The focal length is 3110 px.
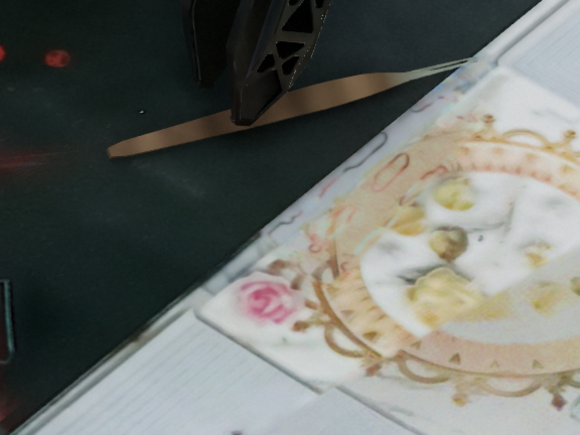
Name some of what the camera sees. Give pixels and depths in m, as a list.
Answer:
- brown tweezers [301,107]: 1.047 m

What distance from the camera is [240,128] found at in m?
1.039

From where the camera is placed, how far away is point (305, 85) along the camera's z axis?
1.061m

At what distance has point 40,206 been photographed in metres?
1.006

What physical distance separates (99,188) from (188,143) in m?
0.038

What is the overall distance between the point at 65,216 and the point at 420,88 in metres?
0.139

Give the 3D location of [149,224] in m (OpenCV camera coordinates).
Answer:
(-0.045, 0.002, 1.004)

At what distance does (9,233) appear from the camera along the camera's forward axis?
3.269 feet

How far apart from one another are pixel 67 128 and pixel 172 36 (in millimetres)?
61

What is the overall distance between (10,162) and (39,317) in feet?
0.238

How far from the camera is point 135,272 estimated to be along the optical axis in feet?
3.240

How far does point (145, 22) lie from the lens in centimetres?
107.9

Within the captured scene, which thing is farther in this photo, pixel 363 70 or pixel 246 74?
pixel 363 70

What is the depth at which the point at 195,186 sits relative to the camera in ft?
3.343

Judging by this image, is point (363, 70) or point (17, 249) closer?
point (17, 249)

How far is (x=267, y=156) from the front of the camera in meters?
1.032

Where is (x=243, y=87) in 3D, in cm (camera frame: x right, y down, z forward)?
(-1.5, -4.2, 100.7)
